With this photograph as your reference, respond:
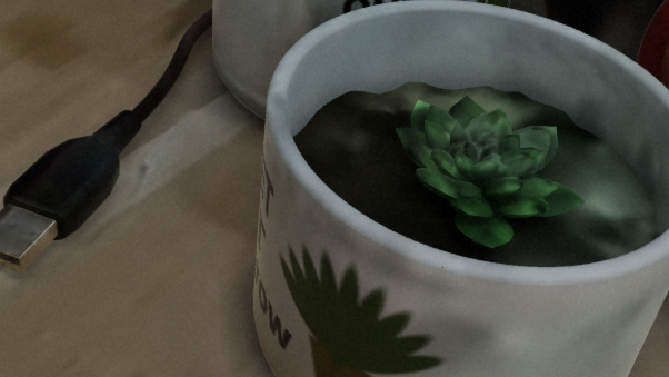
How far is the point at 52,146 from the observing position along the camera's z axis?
237 mm

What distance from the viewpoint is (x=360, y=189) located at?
0.181 metres

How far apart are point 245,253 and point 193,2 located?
106mm

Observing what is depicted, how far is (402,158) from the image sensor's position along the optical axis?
0.624 ft

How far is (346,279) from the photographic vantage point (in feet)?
0.505

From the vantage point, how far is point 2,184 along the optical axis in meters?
0.225

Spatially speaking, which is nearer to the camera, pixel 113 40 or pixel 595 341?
pixel 595 341

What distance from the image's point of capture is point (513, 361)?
154mm

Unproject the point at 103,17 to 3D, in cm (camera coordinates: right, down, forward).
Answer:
(-6.7, -5.0, 28.2)

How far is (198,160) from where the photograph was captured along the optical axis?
0.783 ft

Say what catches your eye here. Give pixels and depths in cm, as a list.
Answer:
- white pot (468, 279): 14.2 cm
- black cable (47, 199): 21.0 cm

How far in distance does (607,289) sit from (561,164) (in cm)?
5.1

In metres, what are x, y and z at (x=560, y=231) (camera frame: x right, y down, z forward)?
(0.042, 0.008, 0.178)

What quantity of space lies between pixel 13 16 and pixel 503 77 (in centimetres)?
14.8

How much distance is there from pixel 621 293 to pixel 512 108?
0.067 metres

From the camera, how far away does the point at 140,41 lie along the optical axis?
0.900ft

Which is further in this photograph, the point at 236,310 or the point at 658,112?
the point at 236,310

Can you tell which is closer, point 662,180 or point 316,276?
point 316,276
